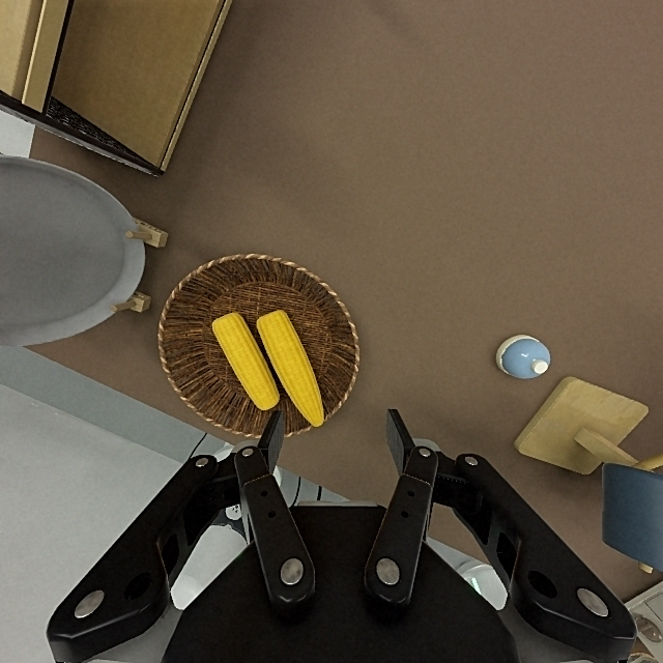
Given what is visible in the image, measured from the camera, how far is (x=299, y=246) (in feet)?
1.102

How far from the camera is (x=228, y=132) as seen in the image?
294 millimetres

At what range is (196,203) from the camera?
319 mm

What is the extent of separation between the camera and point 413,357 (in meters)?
0.390

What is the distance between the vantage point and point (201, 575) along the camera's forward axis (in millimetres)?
370

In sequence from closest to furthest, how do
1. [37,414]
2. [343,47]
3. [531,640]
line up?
1. [531,640]
2. [343,47]
3. [37,414]

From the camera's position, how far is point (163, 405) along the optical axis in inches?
16.44

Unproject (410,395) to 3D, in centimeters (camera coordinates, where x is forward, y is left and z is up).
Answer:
(41.2, -13.5, -10.9)

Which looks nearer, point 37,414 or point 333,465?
point 333,465

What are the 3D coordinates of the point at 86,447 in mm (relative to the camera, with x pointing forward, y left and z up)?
(1235, 1252, -590)

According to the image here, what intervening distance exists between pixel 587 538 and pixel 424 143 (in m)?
0.845

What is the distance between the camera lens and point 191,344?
0.364 m

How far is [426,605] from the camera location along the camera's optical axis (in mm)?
61

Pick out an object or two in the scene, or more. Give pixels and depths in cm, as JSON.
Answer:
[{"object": "wooden mug rack", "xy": [585, 421], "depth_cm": 41.0}, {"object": "wooden plate rack", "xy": [148, 231], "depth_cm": 30.8}, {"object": "brown wicker basket", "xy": [301, 305], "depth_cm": 35.9}, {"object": "yellow corn cob", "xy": [290, 353], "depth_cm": 32.2}]

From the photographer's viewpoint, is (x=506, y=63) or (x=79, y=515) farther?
(x=79, y=515)

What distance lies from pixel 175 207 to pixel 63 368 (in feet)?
4.941

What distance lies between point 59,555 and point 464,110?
1741mm

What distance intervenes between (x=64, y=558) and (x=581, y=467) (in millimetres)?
1657
